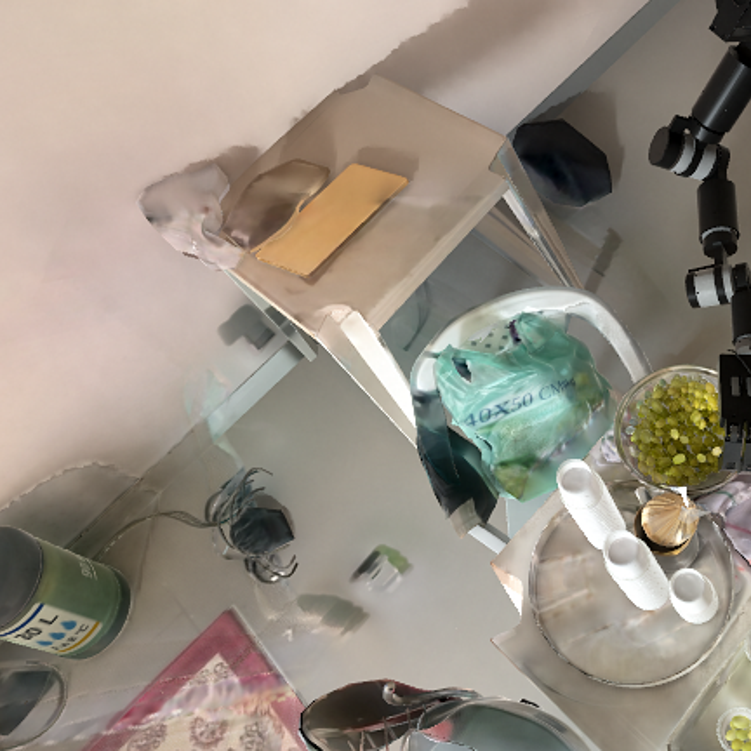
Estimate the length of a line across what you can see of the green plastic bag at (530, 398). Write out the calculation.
True size ≈ 33.6 cm
Edges: (467, 437), (594, 361)
Size in pixels = sqrt((594 - 467)^2 + (437 - 361)^2) = 148 px
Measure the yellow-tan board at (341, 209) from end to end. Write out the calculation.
True size ≈ 36.2 cm
Edges: (281, 268), (382, 170)
Size in pixels = sqrt((382 - 281)^2 + (268 - 170)^2) = 141 px
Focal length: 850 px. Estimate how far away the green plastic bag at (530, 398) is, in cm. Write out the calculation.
Depth = focal length * true size / size in pixels = 850 * 33.6 / 148 = 193.0 cm
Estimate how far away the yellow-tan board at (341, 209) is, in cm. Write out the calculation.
Depth = focal length * true size / size in pixels = 850 * 36.2 / 141 = 218.2 cm
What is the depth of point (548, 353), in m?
1.939
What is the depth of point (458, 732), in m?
1.385
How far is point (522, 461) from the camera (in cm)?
190.2
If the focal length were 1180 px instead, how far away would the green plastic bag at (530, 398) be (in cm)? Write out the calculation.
Depth = focal length * true size / size in pixels = 1180 * 33.6 / 148 = 267.9 cm
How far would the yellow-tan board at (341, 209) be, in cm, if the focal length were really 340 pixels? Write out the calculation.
Depth = focal length * true size / size in pixels = 340 * 36.2 / 141 = 87.3 cm
